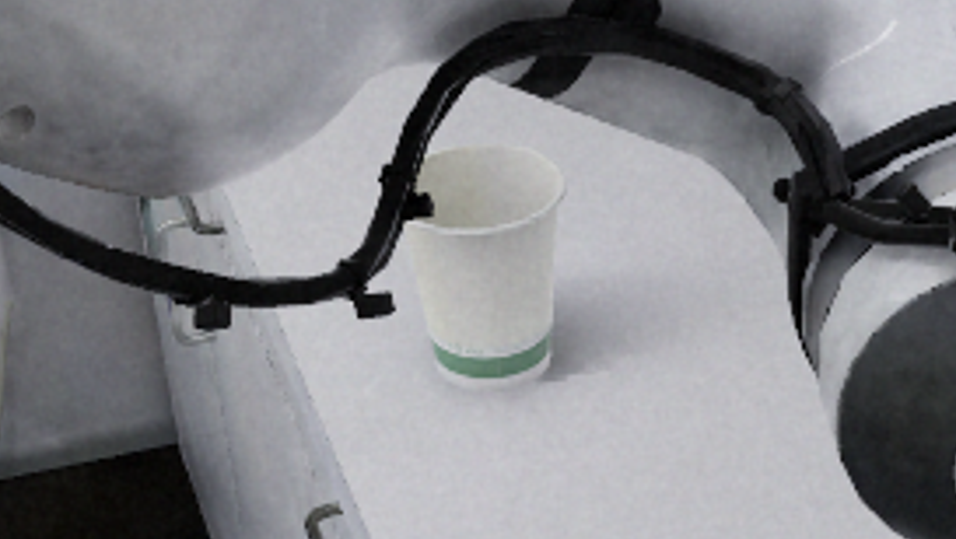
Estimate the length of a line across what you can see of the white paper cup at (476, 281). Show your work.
True size: about 12.7 cm
Opposite edges: (466, 387), (491, 143)
Size in pixels = sqrt((491 - 466)^2 + (387 - 143)^2) = 245 px
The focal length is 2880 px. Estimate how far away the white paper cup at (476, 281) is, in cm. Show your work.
Depth = focal length * true size / size in pixels = 2880 * 12.7 / 245 = 149.3 cm
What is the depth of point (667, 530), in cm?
141.6
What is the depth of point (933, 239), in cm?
65.2
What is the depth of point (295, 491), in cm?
191.0
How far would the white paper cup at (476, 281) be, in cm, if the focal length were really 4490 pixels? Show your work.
Depth = focal length * true size / size in pixels = 4490 * 12.7 / 245 = 232.7 cm
